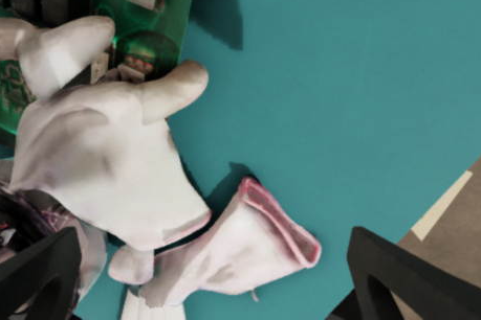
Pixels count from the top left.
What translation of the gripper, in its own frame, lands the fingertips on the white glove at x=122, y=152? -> 4.6 centimeters left, then 0.0 centimeters up, then 6.3 centimeters forward
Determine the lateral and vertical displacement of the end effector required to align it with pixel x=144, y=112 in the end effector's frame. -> 3.3 centimeters left, then 2.2 centimeters up
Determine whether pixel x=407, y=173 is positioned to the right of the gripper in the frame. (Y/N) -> Y
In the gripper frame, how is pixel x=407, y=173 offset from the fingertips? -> 10.2 centimeters right, then 1.4 centimeters down, then 6.5 centimeters forward
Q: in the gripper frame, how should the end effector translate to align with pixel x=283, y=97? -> 3.8 centimeters right, then 2.1 centimeters up
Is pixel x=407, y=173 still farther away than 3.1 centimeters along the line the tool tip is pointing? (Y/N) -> Y
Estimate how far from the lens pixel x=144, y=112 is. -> about 15.9 centimeters
